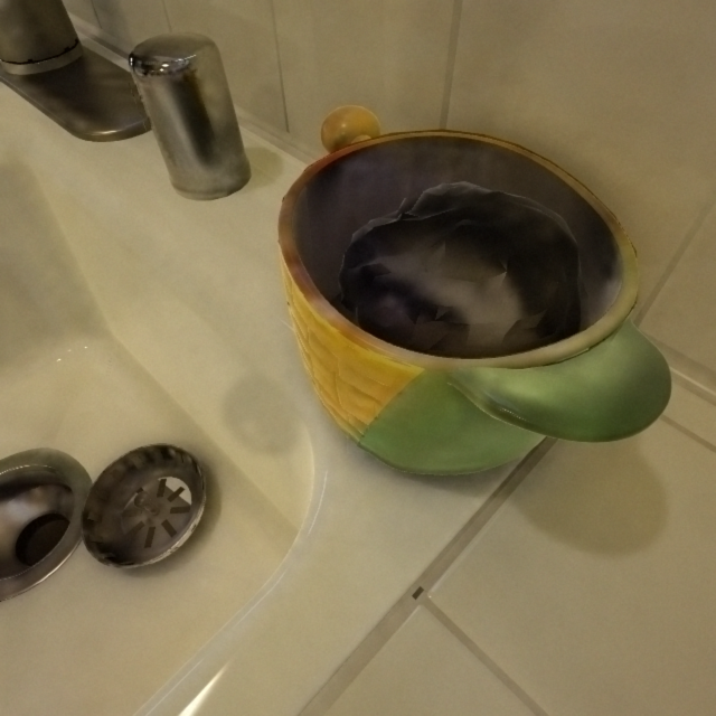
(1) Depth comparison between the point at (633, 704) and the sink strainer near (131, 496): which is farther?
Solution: sink strainer near (131, 496)
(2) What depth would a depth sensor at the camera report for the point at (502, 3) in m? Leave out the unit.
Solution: 0.175
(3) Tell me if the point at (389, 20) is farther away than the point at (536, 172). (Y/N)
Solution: Y
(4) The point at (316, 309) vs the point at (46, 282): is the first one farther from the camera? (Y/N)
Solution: N
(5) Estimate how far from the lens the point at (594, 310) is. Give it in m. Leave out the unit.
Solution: 0.163
